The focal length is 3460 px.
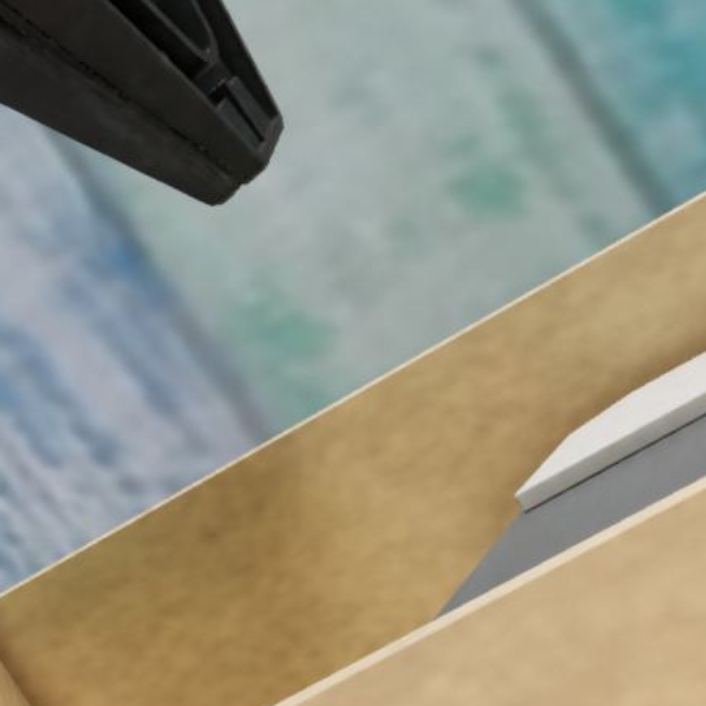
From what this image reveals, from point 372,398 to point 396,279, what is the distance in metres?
0.103

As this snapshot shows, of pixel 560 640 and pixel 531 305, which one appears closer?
pixel 560 640

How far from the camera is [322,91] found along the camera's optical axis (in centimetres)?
60.0

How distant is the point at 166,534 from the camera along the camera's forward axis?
523 millimetres

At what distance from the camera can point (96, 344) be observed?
0.612m

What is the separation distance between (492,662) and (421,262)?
0.269m

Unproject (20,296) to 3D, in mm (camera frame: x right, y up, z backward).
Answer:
(-59, 10, -611)

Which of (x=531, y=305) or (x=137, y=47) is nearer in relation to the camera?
(x=137, y=47)

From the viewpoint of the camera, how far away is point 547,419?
1.635ft

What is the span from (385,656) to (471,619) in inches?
0.40

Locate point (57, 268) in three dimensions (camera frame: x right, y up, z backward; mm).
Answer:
(-52, 15, -610)

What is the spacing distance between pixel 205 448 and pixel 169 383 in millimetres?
13

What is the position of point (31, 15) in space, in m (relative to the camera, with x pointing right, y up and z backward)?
(-0.035, 0.036, -0.374)

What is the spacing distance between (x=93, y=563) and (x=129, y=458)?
0.089m

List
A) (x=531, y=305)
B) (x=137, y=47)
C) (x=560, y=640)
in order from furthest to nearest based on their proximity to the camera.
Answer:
(x=531, y=305) > (x=137, y=47) > (x=560, y=640)

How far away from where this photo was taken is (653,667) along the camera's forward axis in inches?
13.24

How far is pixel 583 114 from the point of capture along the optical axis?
23.56 inches

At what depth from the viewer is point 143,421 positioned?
0.615m

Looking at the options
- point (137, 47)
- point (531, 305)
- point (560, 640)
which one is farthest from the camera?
point (531, 305)

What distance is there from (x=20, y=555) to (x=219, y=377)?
0.049 m

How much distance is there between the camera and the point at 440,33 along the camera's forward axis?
597mm

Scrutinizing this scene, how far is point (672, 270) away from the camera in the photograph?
48.5 centimetres
